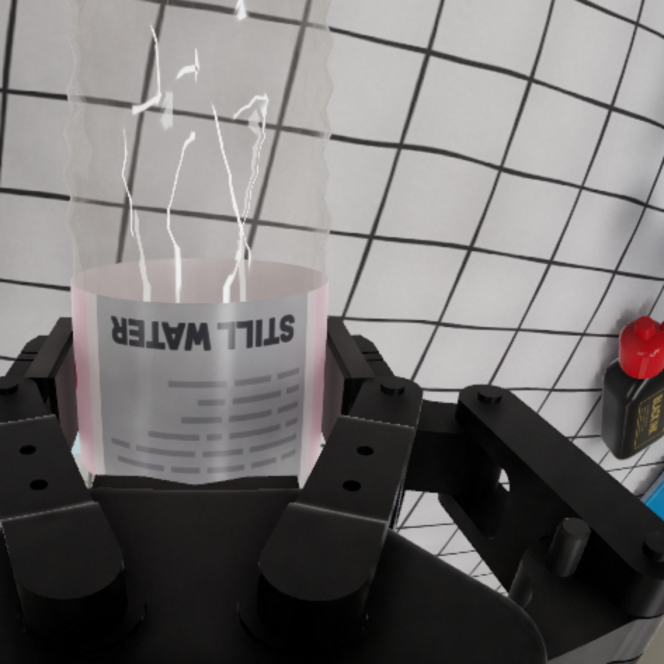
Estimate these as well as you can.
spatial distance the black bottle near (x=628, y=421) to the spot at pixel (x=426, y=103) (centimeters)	22.7
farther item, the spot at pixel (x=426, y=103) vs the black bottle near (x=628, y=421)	black bottle near (x=628, y=421)
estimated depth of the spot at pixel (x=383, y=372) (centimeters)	13.7
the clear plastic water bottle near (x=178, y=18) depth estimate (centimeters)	9.7
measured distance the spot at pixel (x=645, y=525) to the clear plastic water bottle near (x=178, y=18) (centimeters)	11.2
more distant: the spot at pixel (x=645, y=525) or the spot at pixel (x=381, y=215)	spot at pixel (x=381, y=215)
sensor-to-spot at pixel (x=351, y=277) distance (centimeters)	25.3
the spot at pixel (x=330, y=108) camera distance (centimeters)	20.7
